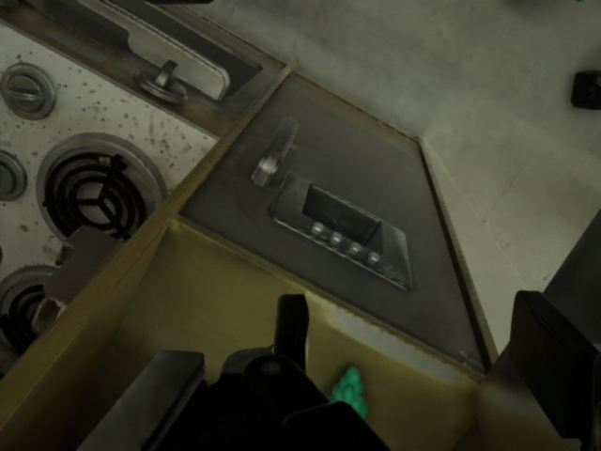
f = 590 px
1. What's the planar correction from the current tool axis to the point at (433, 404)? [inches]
right by 2.5 inches; down by 6.8 inches
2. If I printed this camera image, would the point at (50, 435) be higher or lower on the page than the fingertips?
lower
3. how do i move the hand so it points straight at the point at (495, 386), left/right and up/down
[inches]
right by 3.8 inches; down by 5.6 inches
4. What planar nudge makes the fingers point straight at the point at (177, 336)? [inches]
left by 4.7 inches; down by 5.0 inches
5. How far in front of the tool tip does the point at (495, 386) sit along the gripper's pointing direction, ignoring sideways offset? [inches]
7.2 inches
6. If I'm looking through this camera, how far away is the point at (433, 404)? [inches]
16.7 inches
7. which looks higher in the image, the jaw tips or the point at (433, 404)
the jaw tips
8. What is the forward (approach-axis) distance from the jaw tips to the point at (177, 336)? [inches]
8.9 inches
